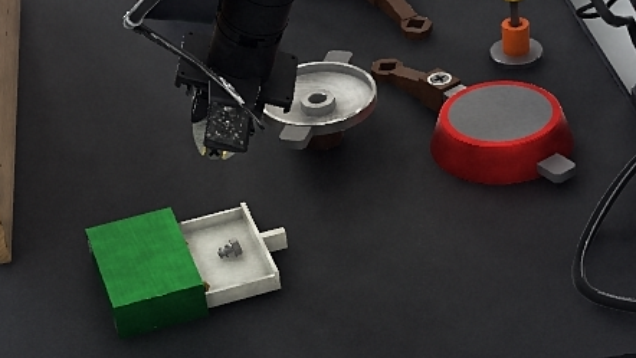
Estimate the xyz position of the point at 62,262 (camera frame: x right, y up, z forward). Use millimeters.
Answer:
(-235, -77, 1640)

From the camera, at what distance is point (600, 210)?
5.217 feet

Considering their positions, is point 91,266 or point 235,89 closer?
point 235,89

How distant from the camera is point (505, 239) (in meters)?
1.601

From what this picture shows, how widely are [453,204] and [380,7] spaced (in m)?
0.380

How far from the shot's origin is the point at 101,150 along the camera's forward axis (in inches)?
70.44

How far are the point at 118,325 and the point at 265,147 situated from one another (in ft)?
1.006

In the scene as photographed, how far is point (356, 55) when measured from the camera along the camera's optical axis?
189.2 centimetres

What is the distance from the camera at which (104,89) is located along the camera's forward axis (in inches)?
74.22

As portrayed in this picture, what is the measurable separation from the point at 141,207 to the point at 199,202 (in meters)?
0.055

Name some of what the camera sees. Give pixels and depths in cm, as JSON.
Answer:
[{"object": "frying pan", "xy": [500, 134], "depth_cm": 167.5}, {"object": "holder", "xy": [512, 52], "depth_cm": 183.8}, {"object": "chest", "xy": [154, 249], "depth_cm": 158.0}]

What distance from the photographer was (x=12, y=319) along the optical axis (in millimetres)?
1577

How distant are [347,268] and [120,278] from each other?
20.2 centimetres

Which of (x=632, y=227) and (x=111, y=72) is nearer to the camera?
(x=632, y=227)

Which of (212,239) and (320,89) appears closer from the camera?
(212,239)

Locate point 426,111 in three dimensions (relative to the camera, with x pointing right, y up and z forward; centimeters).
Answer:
(10.9, 6.8, 178.8)

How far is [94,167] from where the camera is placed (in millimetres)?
1765

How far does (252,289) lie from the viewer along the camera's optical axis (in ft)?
5.111
